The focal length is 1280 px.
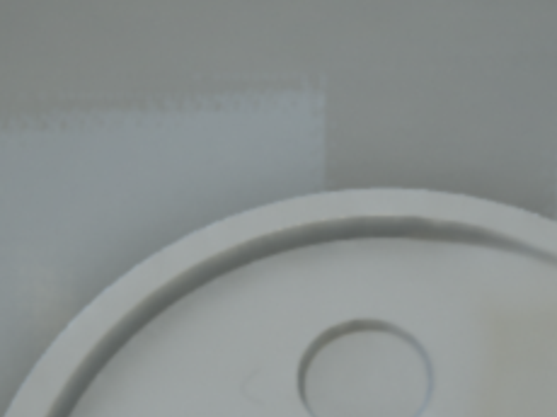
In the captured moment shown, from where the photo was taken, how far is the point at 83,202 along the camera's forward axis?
0.168 m

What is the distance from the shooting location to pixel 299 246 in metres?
0.140

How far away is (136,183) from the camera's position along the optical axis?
6.66 inches

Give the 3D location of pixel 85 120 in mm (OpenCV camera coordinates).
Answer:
(-26, -12, 177)

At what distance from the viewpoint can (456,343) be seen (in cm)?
13.2

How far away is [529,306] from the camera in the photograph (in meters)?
0.133

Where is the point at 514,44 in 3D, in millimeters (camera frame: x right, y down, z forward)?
(34, -24, 181)

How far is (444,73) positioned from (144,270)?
0.203 ft

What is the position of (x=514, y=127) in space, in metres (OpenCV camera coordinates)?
(0.032, -0.011, 0.172)

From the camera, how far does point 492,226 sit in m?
0.137

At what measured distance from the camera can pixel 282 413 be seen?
12.8 centimetres

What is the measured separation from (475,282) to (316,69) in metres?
0.055

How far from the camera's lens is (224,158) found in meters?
0.171

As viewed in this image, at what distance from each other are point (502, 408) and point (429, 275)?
1.8 centimetres

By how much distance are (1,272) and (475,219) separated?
0.199 feet

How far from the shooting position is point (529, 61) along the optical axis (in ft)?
0.588
